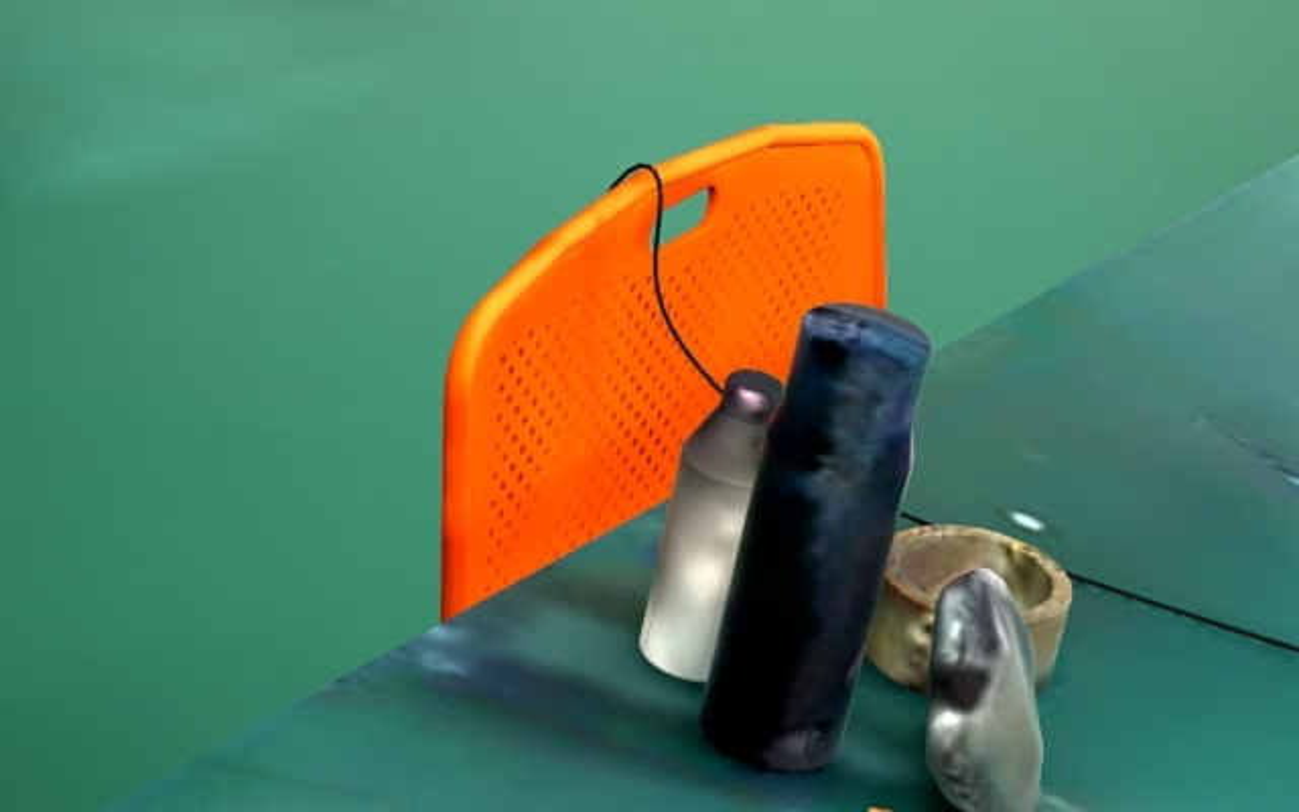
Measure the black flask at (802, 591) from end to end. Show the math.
Real span ≈ 21.5 cm
Edges: (759, 768), (874, 306)
Span in pixels = √((874 - 759)² + (768 - 306)²) = 476 px
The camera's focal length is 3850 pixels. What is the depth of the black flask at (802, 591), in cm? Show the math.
Distance from the camera = focal length · real span / span in pixels = 3850 · 21.5 / 476 = 173.9 cm
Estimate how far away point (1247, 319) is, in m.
2.295
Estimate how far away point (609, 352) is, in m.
2.040
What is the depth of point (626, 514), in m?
2.093
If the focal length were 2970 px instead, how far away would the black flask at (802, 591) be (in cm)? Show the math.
Distance from the camera = focal length · real span / span in pixels = 2970 · 21.5 / 476 = 134.1 cm
